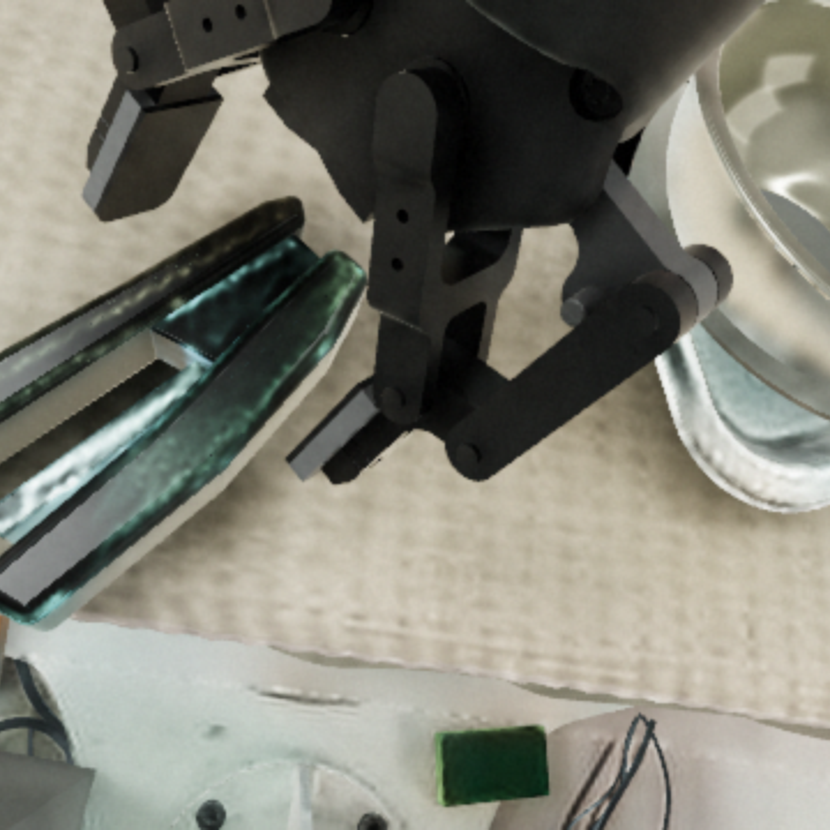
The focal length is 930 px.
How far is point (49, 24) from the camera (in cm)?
27.4
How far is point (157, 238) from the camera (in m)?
0.26
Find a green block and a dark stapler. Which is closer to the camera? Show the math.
Green block: at (494, 778), depth ≈ 91.7 cm
Dark stapler: at (130, 492), depth ≈ 21.4 cm
Compare the depths: 21.4 < 91.7
Closer to the camera: dark stapler
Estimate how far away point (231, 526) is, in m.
0.25
